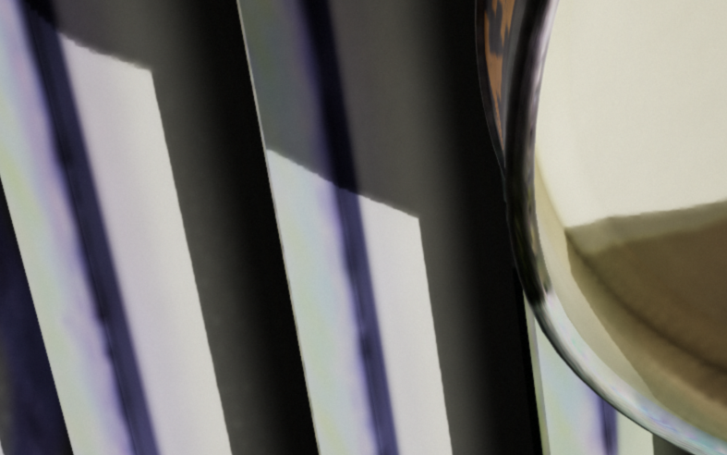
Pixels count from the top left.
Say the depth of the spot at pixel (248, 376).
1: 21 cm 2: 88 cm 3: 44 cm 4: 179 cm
1
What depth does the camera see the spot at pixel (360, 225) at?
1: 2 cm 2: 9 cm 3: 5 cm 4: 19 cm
4
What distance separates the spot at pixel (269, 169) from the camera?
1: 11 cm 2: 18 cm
2
